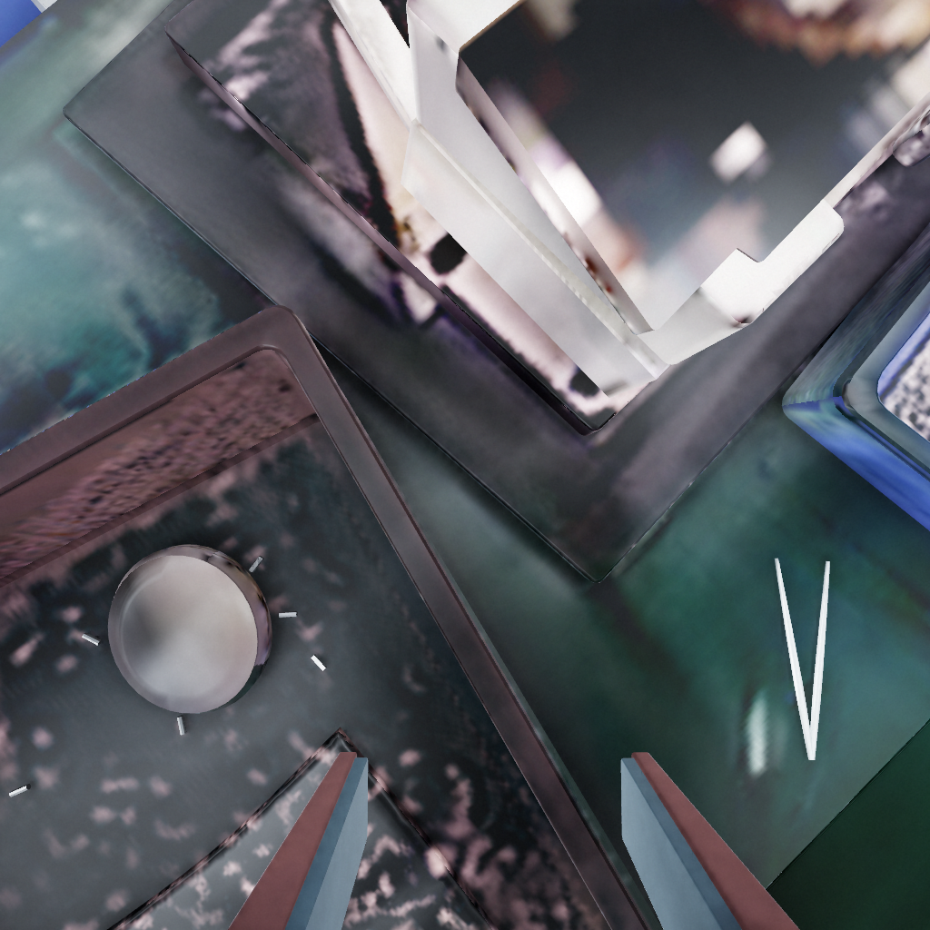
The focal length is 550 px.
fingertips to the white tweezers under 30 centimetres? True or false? True
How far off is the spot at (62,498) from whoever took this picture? The spot at (62,498) sits about 16 centimetres away.
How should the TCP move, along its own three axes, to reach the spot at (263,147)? Go 8 centimetres to the left, 20 centimetres up and 5 centimetres forward.
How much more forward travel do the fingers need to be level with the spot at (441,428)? 5 centimetres ahead.
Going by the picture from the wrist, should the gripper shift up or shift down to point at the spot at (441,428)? Shift up.
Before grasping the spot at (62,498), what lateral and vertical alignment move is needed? The move is 13 centimetres to the left and 7 centimetres up.
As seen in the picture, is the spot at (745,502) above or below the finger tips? In the picture, the spot at (745,502) is above the finger tips.
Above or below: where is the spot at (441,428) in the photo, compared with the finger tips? The spot at (441,428) appears above the finger tips in the photo.
